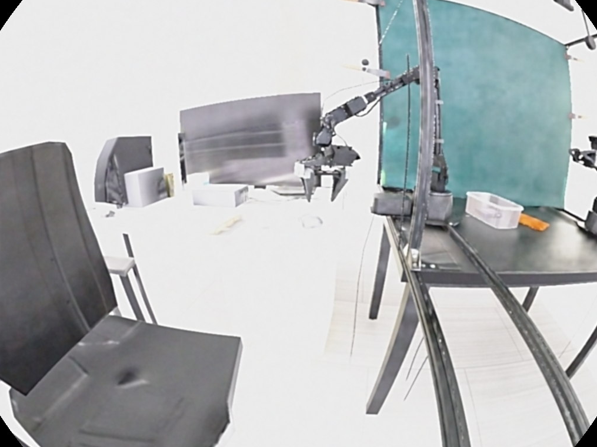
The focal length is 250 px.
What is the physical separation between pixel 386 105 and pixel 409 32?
400 millimetres

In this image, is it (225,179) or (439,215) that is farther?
(225,179)

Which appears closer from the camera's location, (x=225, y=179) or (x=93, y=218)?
(x=93, y=218)

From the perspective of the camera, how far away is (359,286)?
1.608 meters

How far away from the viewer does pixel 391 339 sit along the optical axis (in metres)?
0.612

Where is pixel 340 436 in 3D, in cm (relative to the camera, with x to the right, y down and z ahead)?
(15.6, 78.9, 65.3)

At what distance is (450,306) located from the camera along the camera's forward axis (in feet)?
4.315

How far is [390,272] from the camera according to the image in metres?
1.759

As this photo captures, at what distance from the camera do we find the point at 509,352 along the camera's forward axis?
2.803 ft

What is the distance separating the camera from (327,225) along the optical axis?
2.288 feet

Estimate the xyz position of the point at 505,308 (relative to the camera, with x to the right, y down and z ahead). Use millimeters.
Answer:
(336, 139, 280)

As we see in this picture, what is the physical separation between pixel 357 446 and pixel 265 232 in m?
0.839

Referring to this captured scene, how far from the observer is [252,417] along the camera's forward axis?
2.421 ft

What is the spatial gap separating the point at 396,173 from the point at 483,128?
0.512 metres

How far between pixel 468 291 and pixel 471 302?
0.139m

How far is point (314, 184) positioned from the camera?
1.069 meters

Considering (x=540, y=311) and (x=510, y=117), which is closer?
(x=510, y=117)
